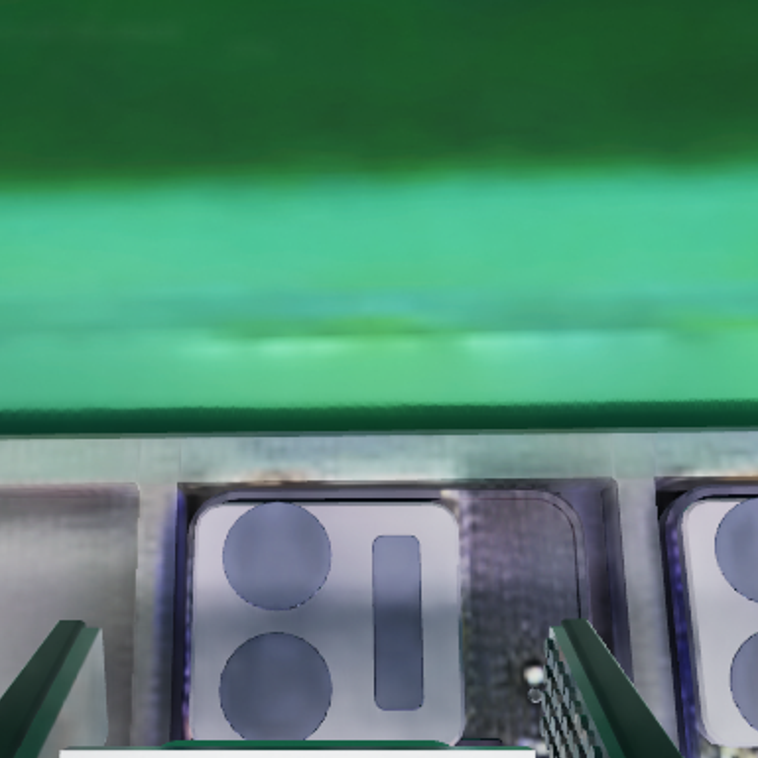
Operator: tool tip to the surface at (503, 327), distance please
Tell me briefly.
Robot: Around 9.3 cm to the surface at (503, 327).
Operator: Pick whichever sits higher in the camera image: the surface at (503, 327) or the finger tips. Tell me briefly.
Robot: In the camera image, the surface at (503, 327) appears higher than the finger tips.
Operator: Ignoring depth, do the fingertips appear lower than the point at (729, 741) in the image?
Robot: No.
